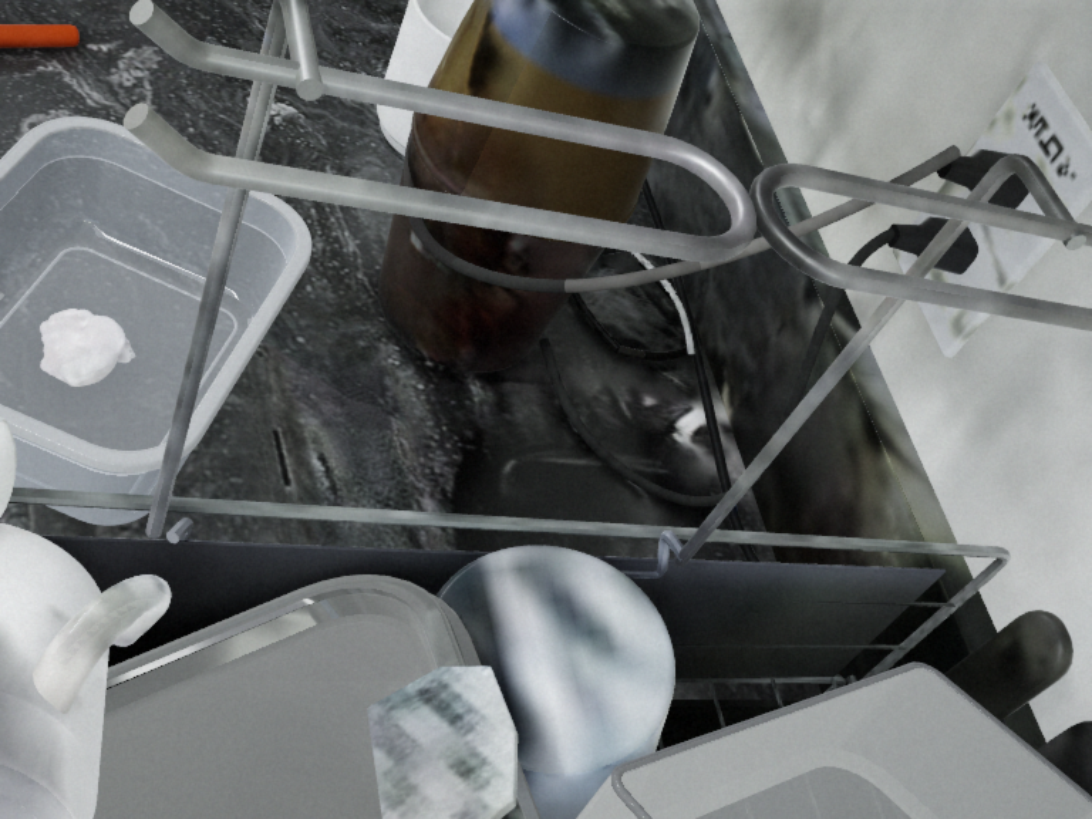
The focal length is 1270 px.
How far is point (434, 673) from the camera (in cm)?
34.0
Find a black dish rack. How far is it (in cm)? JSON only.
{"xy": [789, 637], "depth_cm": 49.1}
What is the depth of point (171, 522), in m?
0.547
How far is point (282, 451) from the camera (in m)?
0.593
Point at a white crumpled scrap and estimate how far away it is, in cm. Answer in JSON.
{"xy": [95, 346], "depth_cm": 56.4}
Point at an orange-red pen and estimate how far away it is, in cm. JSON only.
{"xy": [36, 39], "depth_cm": 70.0}
